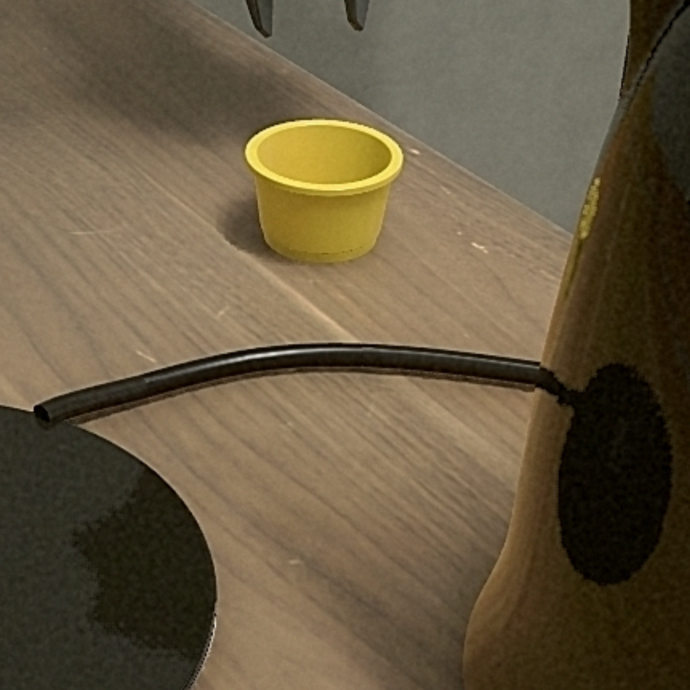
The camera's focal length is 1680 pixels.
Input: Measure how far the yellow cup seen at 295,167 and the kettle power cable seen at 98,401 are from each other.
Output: 0.149 metres
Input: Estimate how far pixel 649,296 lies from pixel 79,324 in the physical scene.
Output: 0.270 metres
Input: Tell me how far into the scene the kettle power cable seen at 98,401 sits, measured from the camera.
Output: 0.495 metres
